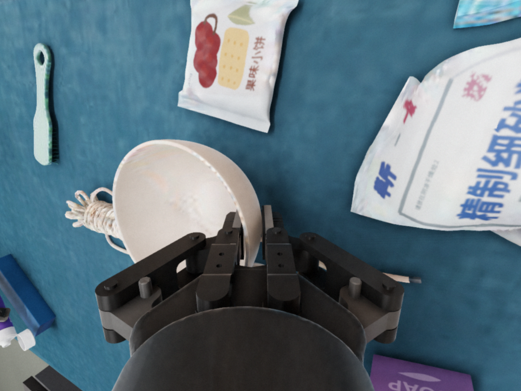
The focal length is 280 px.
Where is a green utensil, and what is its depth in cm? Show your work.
Location: (41, 134)
Endpoints: (38, 43), (47, 164)
Apparent span = √((47 − 38)² + (164 − 43)²) = 121 px
Physical span ≈ 15.5 cm
Depth = focal length × physical span / apparent span = 280 × 15.5 / 121 = 35.9 cm
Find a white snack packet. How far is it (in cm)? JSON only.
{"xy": [253, 40], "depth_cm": 20.9}
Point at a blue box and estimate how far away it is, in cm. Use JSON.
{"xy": [22, 291], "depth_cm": 54.2}
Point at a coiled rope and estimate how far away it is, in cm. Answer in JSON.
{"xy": [96, 209], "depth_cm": 34.6}
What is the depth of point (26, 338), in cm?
50.5
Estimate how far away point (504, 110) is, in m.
0.140
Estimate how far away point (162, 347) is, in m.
0.067
